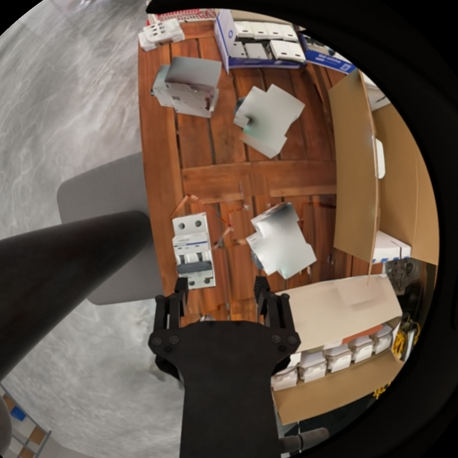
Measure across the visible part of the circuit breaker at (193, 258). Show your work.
True span: about 9.4 cm
Endpoints: (187, 214), (198, 289)
Span in pixels = sqrt((198 - 187)^2 + (289 - 214)^2) = 76 px
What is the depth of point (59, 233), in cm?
22.3
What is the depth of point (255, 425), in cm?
6.4
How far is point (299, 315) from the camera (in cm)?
26.4
